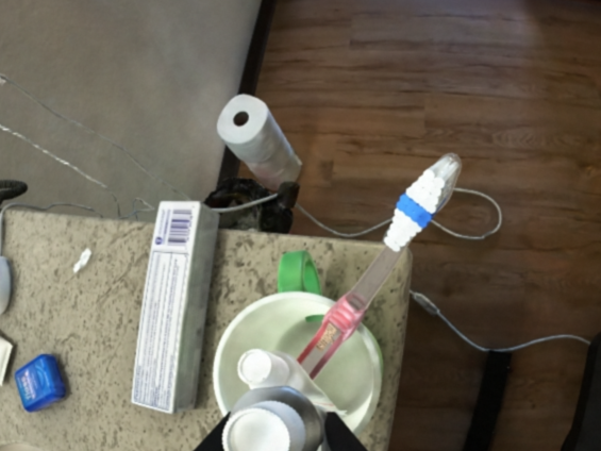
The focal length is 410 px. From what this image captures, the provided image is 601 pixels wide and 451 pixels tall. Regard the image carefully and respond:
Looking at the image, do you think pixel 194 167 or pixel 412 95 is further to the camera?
pixel 412 95

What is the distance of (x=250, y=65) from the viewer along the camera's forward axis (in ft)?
4.400

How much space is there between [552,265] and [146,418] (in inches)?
42.83

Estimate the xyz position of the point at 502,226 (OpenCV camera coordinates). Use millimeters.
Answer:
(569, 2, 1048)

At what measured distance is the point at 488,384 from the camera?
867 mm

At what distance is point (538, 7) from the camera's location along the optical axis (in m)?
1.207

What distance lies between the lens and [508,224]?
1.044 m

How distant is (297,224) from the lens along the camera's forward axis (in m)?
1.199

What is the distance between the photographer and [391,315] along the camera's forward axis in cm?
24.7

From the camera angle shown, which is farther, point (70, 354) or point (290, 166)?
point (290, 166)

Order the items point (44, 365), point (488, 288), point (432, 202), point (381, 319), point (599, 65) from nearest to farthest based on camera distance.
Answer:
1. point (432, 202)
2. point (381, 319)
3. point (44, 365)
4. point (488, 288)
5. point (599, 65)

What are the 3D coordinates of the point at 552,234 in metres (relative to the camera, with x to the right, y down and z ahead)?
(0.717, 0.027, 1.003)

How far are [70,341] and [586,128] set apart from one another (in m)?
1.405

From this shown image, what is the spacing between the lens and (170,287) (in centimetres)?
25.6

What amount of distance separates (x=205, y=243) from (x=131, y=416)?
0.148 m

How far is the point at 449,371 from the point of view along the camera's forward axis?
3.210 feet

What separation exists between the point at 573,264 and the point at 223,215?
0.972 meters
